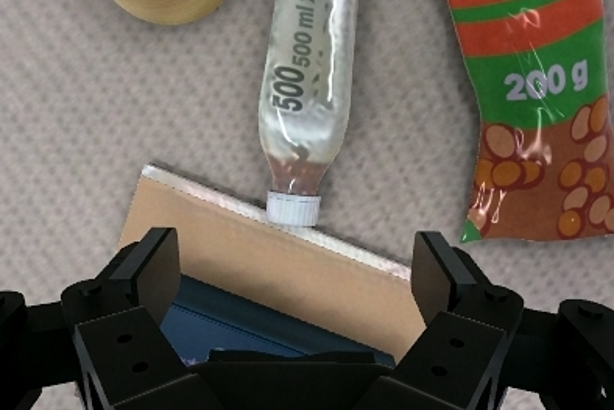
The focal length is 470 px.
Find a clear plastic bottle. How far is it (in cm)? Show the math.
Location: (304, 10)
Opposite edges: (271, 24), (355, 33)
Span in pixels = sqrt((355 - 271)^2 + (33 - 24)^2) = 84 px
Physical span ≈ 4.5 cm
Depth = focal length * physical span / span in pixels = 470 * 4.5 / 84 = 25.2 cm
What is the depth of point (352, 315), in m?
0.297
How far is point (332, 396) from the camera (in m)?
0.077
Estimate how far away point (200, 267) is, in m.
0.291
